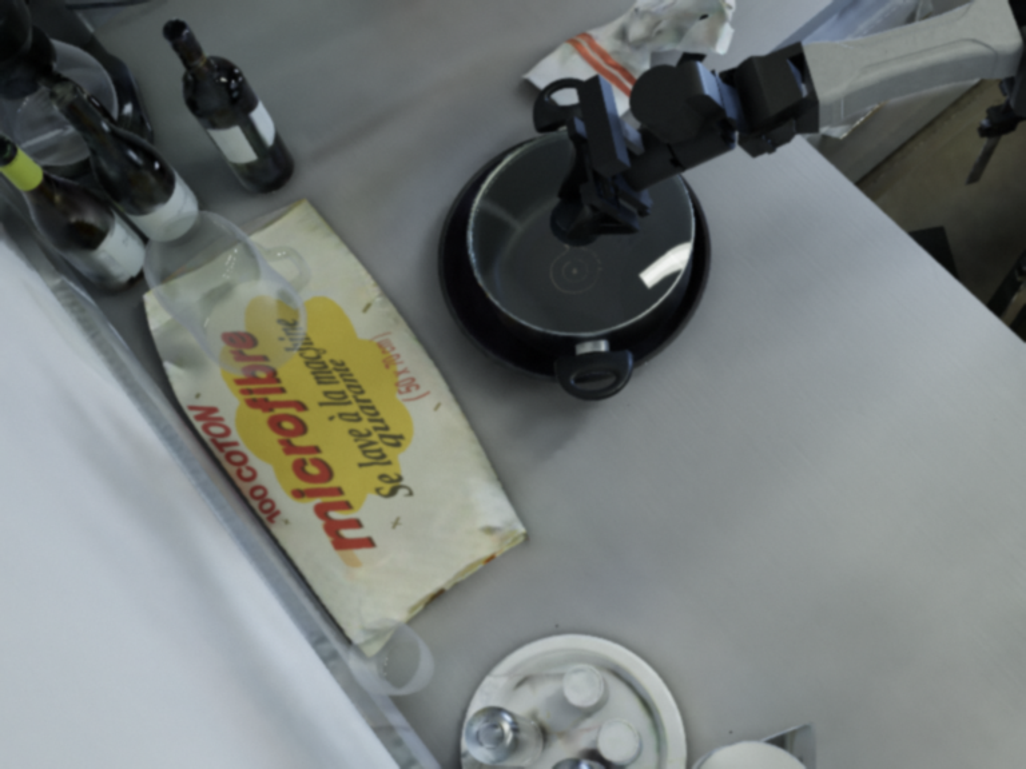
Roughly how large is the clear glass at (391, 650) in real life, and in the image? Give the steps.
Actual size: about 7.6 cm
Opposite edges: (391, 618), (391, 695)
Size in the image = 695 - 618 = 77 px
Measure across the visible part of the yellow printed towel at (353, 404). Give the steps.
Actual size: about 26.5 cm
Opposite edges: (237, 486), (427, 353)
Size in the image = sqrt((427 - 237)^2 + (486 - 353)^2) = 232 px
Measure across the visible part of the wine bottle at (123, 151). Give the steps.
Actual size: about 6.7 cm
Opposite edges: (95, 175), (140, 137)
Size in the image = sqrt((140 - 95)^2 + (175 - 137)^2) = 59 px
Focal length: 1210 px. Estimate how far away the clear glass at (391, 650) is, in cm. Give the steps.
Distance from the camera = focal length * actual size / size in the image = 1210 * 7.6 / 77 = 119.4 cm
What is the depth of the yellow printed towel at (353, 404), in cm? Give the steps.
Distance from the camera = focal length * actual size / size in the image = 1210 * 26.5 / 232 = 138.2 cm
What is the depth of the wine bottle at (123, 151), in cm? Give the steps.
Distance from the camera = focal length * actual size / size in the image = 1210 * 6.7 / 59 = 137.4 cm
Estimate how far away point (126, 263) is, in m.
1.446
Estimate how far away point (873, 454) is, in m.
1.315
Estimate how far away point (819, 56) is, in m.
1.087
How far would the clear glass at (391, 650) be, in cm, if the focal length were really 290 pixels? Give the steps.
Distance from the camera = focal length * actual size / size in the image = 290 * 7.6 / 77 = 28.6 cm
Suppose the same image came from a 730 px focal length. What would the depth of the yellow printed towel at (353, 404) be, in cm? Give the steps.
Distance from the camera = focal length * actual size / size in the image = 730 * 26.5 / 232 = 83.4 cm
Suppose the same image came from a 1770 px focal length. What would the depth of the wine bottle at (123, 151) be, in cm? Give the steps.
Distance from the camera = focal length * actual size / size in the image = 1770 * 6.7 / 59 = 201.0 cm
